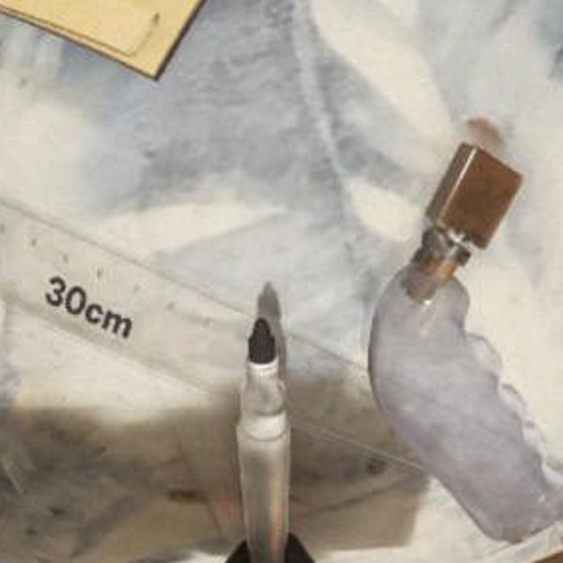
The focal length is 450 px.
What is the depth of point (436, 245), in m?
0.094
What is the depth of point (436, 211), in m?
0.093
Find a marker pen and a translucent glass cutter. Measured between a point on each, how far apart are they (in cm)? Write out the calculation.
Marker pen: pixel (263, 506), depth ~ 10.5 cm
Translucent glass cutter: pixel (454, 430), depth ~ 11.4 cm
Offset across the image ~ 5.4 cm
Depth offset = 11.4 - 10.5 = 0.9 cm
Straight-line distance = sqrt(offset across the image**2 + depth offset**2) = sqrt(5.4**2 + 0.9**2) = 5.5 cm
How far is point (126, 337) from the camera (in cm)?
11.6
